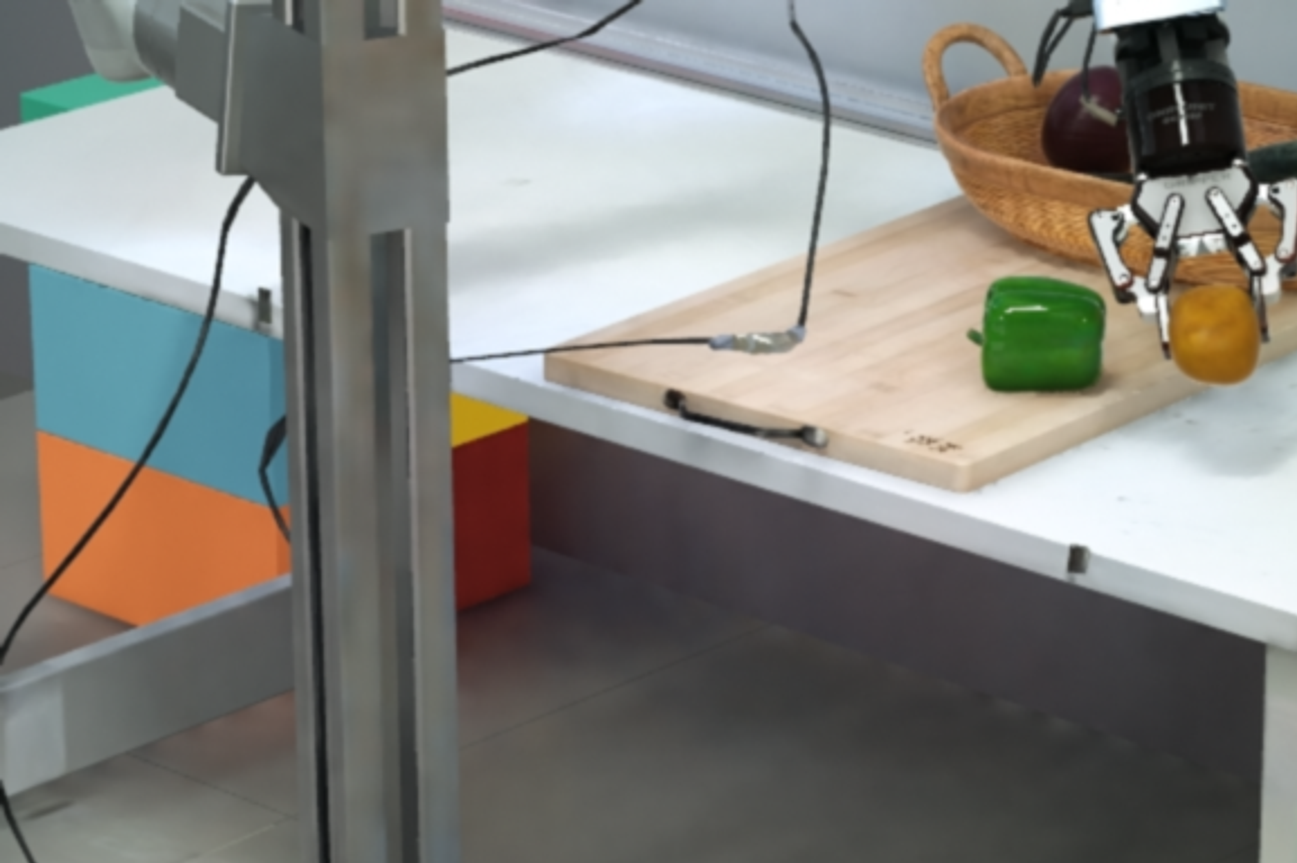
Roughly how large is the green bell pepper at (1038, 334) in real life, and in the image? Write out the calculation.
Real size ≈ 9.4 cm
Edge pixels: (966, 334), (1105, 334)
Size in pixels = 1105 - 966 = 139 px
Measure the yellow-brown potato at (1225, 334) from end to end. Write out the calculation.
Real size ≈ 5.9 cm
Edge pixels: (1167, 334), (1261, 334)
Size in pixels = 1261 - 1167 = 94 px
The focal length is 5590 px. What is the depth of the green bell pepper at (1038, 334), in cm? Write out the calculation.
Distance from the camera = focal length × real size / size in pixels = 5590 × 9.4 / 139 = 378.0 cm
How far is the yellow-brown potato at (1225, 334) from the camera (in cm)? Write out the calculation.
Distance from the camera = focal length × real size / size in pixels = 5590 × 5.9 / 94 = 350.9 cm
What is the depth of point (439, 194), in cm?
336.4
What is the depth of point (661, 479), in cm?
488.5
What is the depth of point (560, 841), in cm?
439.8
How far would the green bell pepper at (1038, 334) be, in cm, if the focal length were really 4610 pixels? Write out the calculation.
Distance from the camera = focal length × real size / size in pixels = 4610 × 9.4 / 139 = 311.8 cm
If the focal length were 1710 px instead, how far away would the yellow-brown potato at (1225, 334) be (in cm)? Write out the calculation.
Distance from the camera = focal length × real size / size in pixels = 1710 × 5.9 / 94 = 107.3 cm
